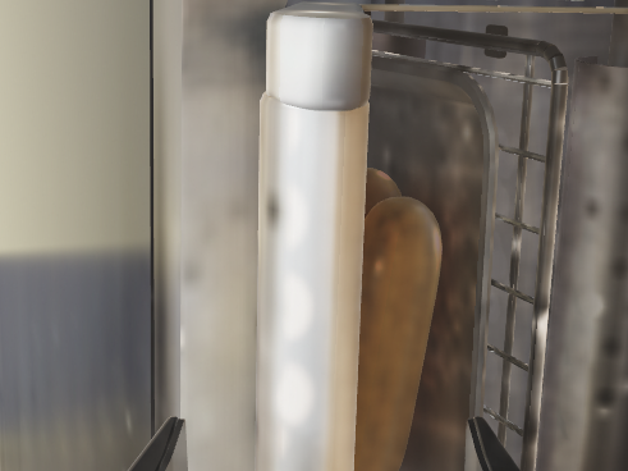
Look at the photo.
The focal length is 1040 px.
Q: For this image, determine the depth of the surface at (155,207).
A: The surface at (155,207) sits about 233mm away.
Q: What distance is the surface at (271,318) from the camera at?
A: Around 192mm.
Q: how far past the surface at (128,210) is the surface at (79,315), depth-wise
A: I'd say 53mm.
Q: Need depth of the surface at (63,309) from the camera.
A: It's 320mm away.
